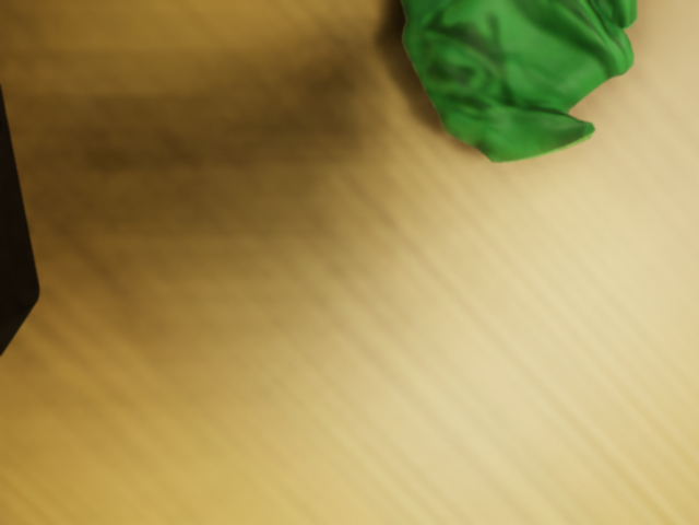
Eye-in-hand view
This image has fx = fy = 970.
Input: my fingertips and the surface at (245, 494): how far apart?
(a) 2 inches
(b) 1 inch
(c) 5 inches
Output: c
Input: In the camera's picture, would you move the gripper up or down to point at the surface at (163, 479)?
(a) down
(b) up
Output: a
Input: In gripper-forward terms, how far away is the surface at (163, 479) from the tips?
(a) 6 inches
(b) 3 inches
(c) 13 inches
Output: b
